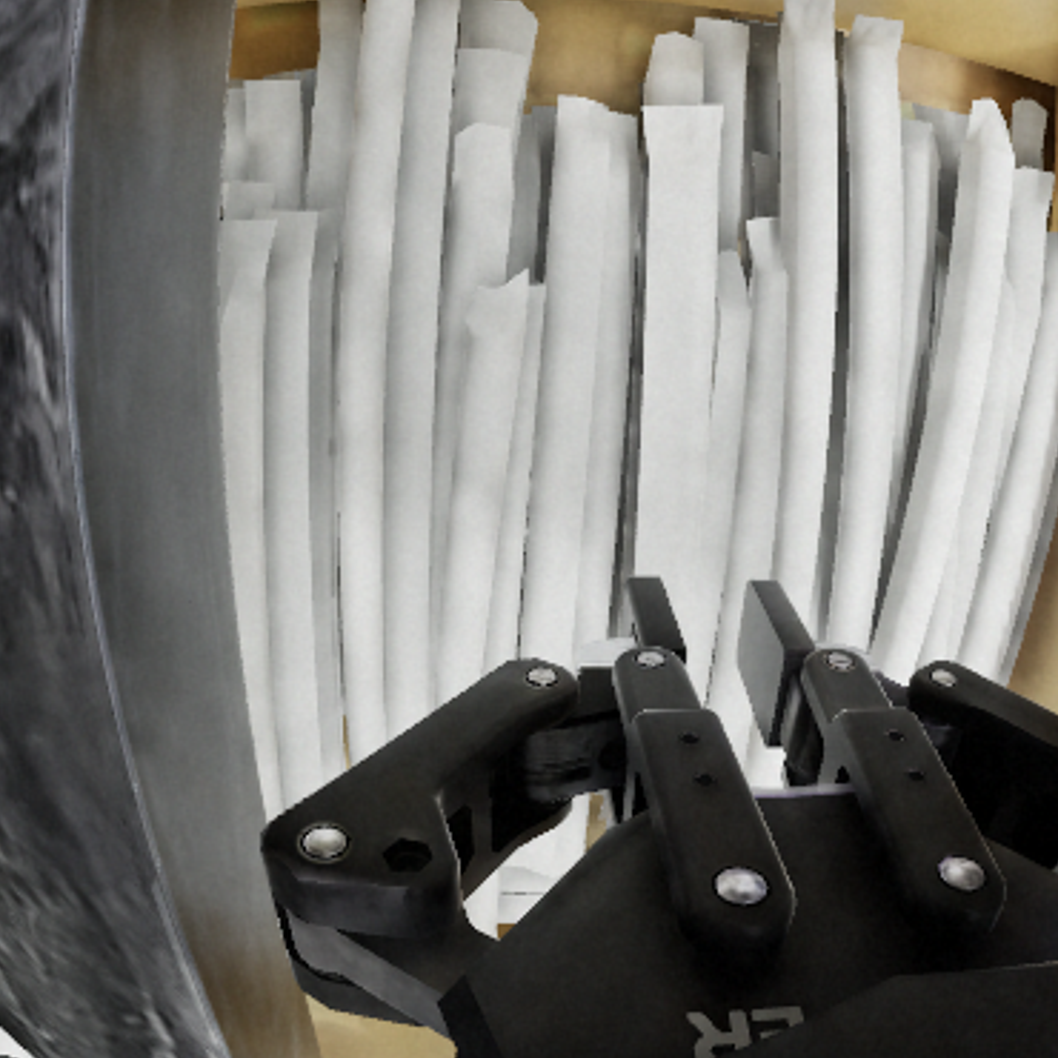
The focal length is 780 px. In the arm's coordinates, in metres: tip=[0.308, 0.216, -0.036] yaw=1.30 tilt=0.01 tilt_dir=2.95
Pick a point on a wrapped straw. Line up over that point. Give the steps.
Wrapped straw: pixel (681, 255)
Where the gripper would land: (682, 574)
Offset right in the picture ≈ -0.005 m
Offset up in the picture ≈ 0.079 m
Picture right, in the arm's axes = (cos(yaw), sin(yaw)) = (cos(1.30), sin(1.30)) = (0.267, 0.964)
Picture up, in the arm's axes = (-sin(yaw), cos(yaw)) = (-0.964, 0.267)
Move = offset right * picture right + offset up * picture up = -0.005 * (0.267, 0.964) + 0.079 * (-0.964, 0.267) = (-0.077, 0.016) m
Goal = tip + move = (0.308, 0.216) + (-0.077, 0.016) = (0.231, 0.232) m
Distance to move = sqrt((-0.077)^2 + 0.016^2) = 0.079 m
Lined up already (within 0.02 m)? 0.079 >= 0.02, so no
